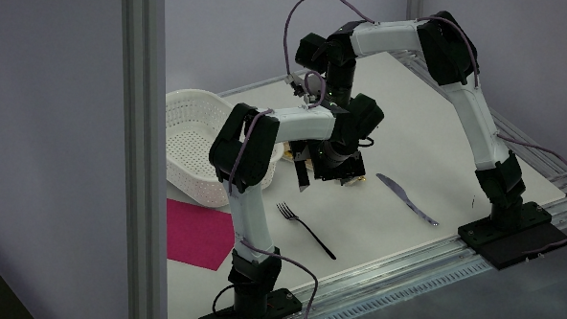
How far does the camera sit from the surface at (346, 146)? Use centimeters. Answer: 344
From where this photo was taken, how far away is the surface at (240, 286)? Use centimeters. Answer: 344
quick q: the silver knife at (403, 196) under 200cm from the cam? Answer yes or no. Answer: no
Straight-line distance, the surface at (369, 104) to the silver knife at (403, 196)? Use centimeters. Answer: 44
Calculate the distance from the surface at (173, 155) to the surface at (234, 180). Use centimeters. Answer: 71
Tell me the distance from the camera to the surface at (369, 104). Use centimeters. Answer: 348
